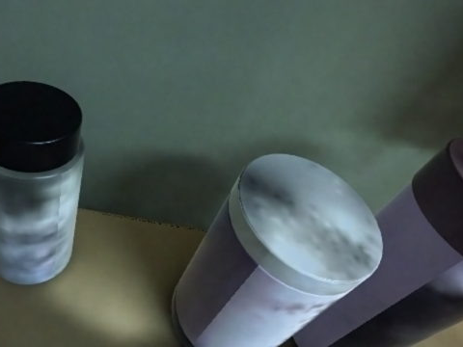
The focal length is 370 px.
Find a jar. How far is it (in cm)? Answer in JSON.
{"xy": [26, 145], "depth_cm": 16.4}
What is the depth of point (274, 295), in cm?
17.8
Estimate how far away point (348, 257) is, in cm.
17.5
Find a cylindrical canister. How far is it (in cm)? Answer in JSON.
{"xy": [270, 226], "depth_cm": 17.3}
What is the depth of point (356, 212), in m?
0.201
